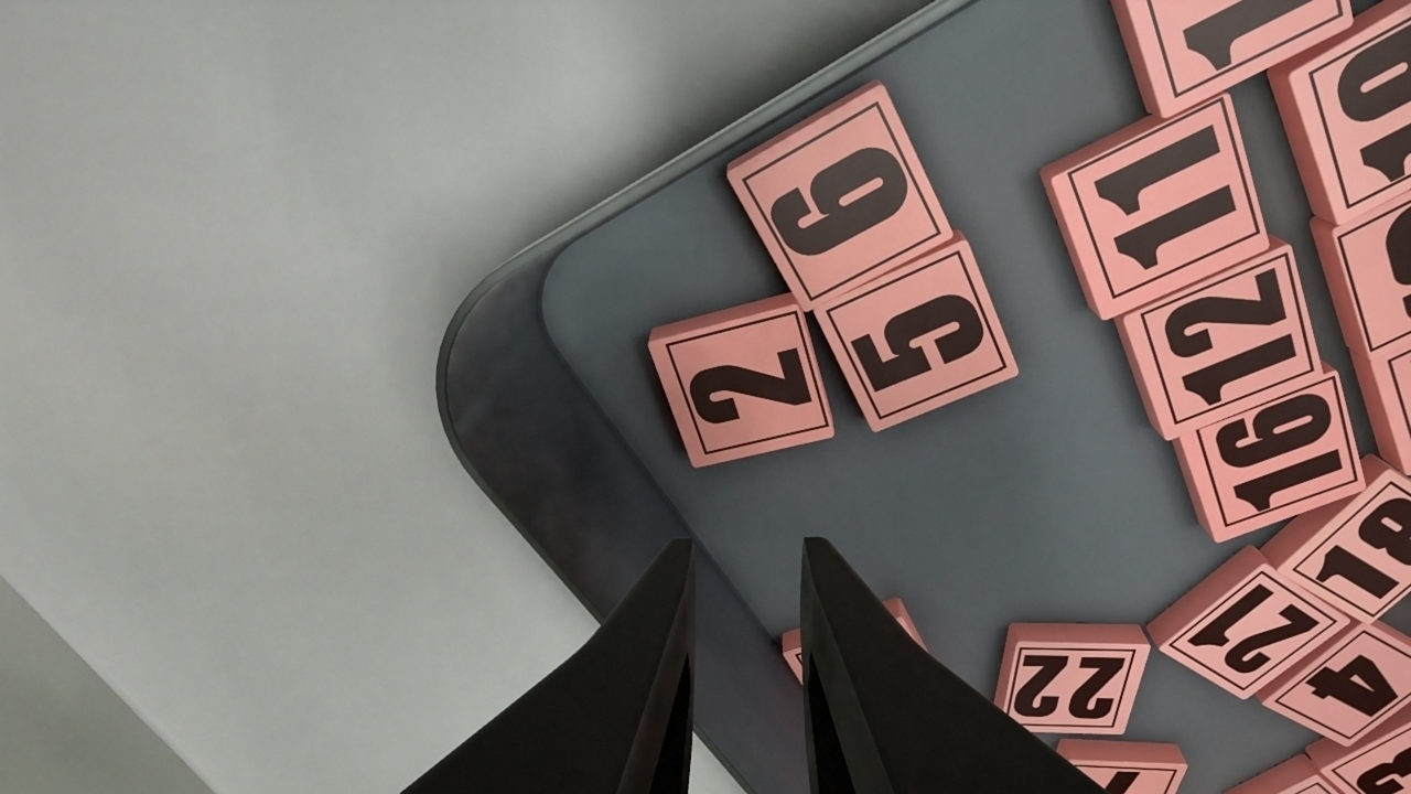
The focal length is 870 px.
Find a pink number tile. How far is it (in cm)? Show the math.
Location: (757, 393)
Edges: (669, 401), (817, 362)
Size in pixels = √((817 − 669)² + (401 − 362)²) = 153 px
Physical size ≈ 3.0 cm
Distance = focal length × physical size / size in pixels = 870 × 3.0 / 153 = 17.1 cm
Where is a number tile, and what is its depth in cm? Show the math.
Location: (941, 315)
Edges: (842, 369), (990, 300)
Size in pixels = √((990 − 842)² + (369 − 300)²) = 163 px
Physical size ≈ 3.0 cm
Distance = focal length × physical size / size in pixels = 870 × 3.0 / 163 = 16.0 cm
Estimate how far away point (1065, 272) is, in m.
0.163
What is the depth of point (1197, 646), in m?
0.196
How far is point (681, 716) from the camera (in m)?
0.101
